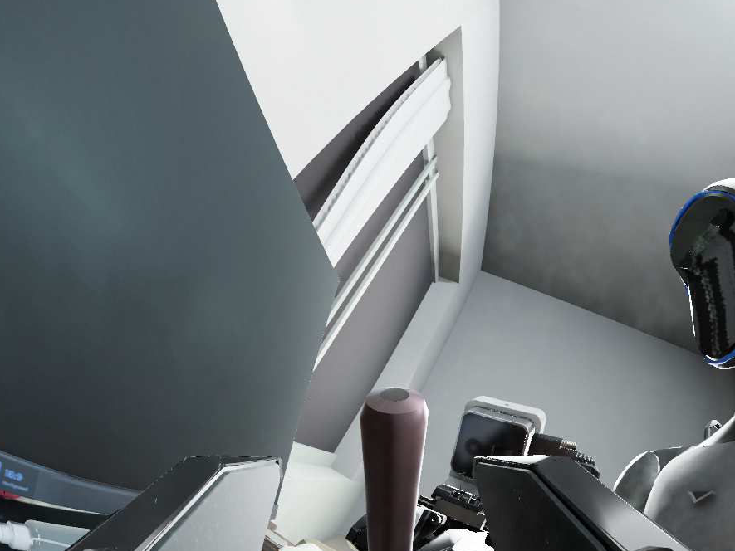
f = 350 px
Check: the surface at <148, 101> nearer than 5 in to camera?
no
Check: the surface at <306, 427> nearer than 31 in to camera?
no
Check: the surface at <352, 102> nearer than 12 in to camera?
no
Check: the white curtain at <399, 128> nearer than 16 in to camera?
no
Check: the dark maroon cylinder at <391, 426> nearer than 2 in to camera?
no
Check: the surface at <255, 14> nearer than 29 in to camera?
yes
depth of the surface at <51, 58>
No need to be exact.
4 in
